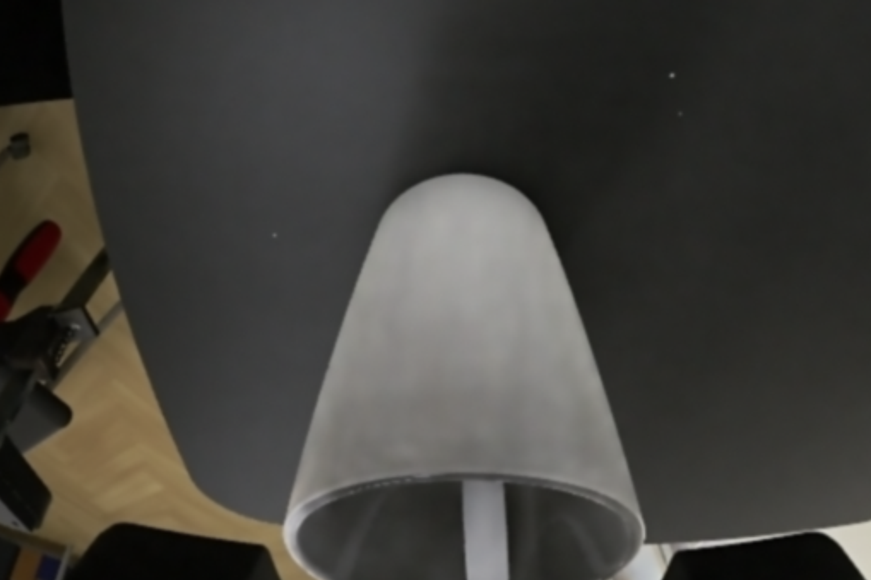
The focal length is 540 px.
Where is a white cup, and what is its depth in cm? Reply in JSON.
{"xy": [426, 325], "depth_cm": 12.0}
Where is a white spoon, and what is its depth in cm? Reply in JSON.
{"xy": [488, 556], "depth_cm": 14.8}
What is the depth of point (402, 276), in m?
0.14
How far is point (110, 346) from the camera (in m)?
1.30
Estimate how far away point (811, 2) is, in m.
0.14
